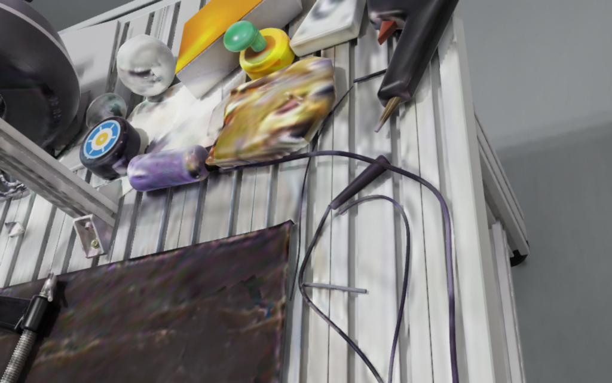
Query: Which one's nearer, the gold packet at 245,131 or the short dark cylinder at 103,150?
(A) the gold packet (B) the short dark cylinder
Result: A
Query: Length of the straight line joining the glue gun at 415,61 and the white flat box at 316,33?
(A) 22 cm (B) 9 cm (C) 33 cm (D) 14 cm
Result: D
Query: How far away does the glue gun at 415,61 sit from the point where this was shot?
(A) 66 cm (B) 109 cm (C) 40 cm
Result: A
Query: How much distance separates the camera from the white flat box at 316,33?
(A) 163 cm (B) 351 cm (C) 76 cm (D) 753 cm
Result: C
